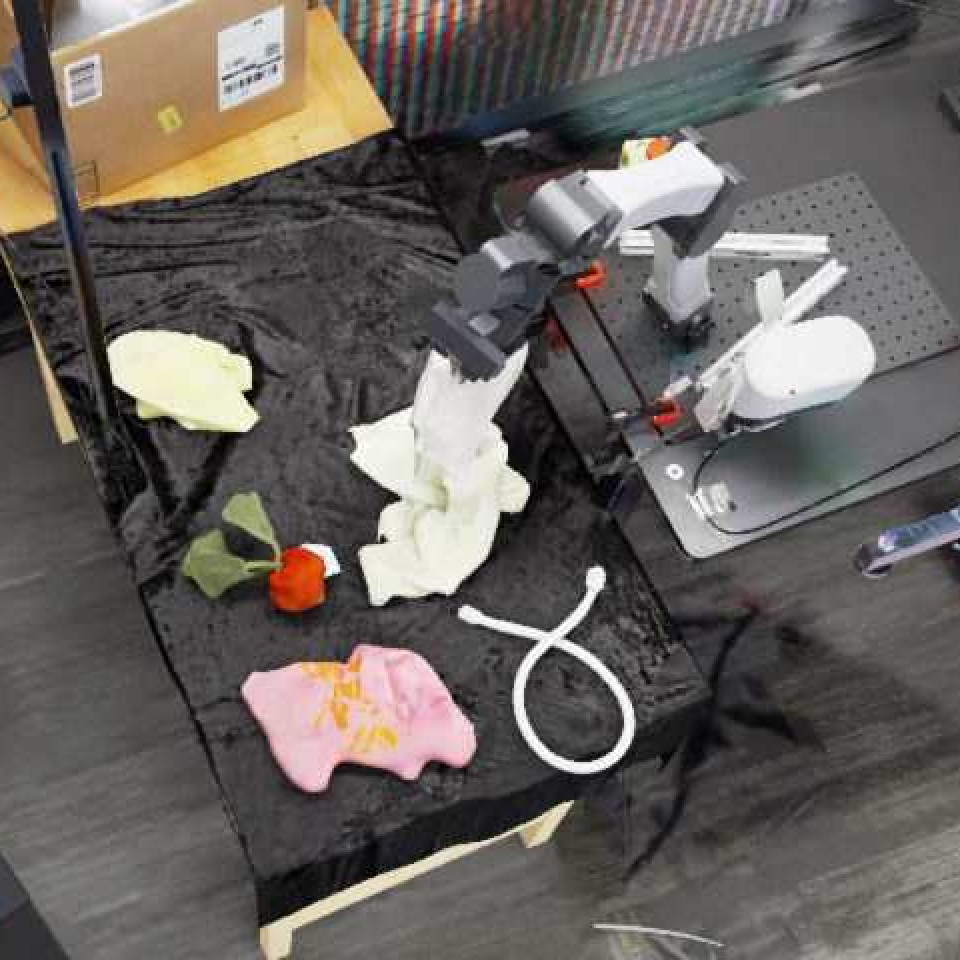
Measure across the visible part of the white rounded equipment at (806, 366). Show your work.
Physical span ≈ 21.2 cm
Opposite edges: (698, 403), (871, 345)
Apparent span = √((871 - 698)² + (403 - 345)²) = 182 px
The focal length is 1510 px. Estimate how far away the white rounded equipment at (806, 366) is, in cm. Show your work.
Depth = focal length × physical span / apparent span = 1510 × 21.2 / 182 = 175.9 cm
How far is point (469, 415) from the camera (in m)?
1.72
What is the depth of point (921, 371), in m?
2.01
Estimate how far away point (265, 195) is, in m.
2.15
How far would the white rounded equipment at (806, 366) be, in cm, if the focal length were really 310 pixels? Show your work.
Depth = focal length × physical span / apparent span = 310 × 21.2 / 182 = 36.1 cm
